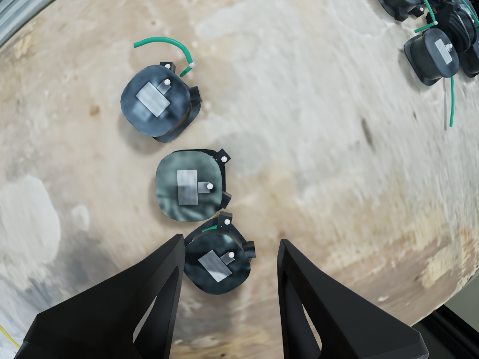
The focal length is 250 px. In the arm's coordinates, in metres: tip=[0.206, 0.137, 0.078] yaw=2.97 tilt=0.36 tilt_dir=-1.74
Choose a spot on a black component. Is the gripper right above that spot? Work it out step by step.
Black component: pixel (158, 115)
Where the gripper would land: (231, 241)
Gap right in the picture ≈ -0.038 m
Gap up in the picture ≈ 0.059 m
Picture right, in the arm's axes = (cos(yaw), sin(yaw)) = (cos(2.97), sin(2.97)) = (-0.985, 0.171)
Picture up, in the arm's axes = (-sin(yaw), cos(yaw)) = (-0.171, -0.985)
Move = gap right × picture right + gap up × picture up = -0.038 × (-0.985, 0.171) + 0.059 × (-0.171, -0.985) = (0.027, -0.065) m
Target = tip + move = (0.206, 0.137) + (0.027, -0.065) = (0.233, 0.072) m
Length of the move = √(0.027² + (-0.065)²) = 0.070 m
Lined up (within 0.02 m)? 0.070 ≥ 0.02, so no
